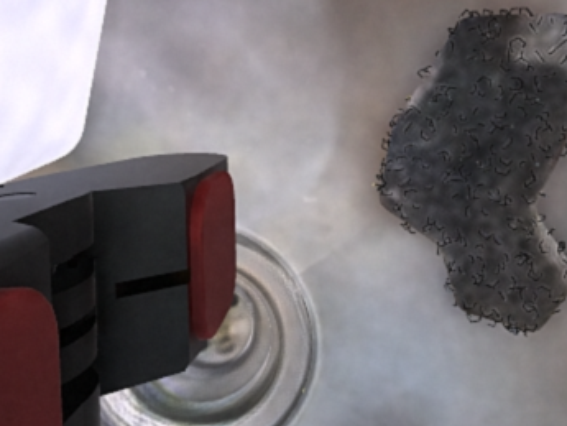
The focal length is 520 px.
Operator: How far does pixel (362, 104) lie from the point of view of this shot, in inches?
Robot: 9.3 in
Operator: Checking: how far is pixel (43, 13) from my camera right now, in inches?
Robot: 7.5 in
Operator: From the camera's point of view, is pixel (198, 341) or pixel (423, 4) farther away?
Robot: Pixel (423, 4)
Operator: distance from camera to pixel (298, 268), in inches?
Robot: 10.4 in
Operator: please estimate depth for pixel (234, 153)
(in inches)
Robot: 10.1 in
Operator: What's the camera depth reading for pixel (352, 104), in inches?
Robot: 9.3 in
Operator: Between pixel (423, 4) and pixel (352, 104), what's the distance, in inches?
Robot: 2.2 in
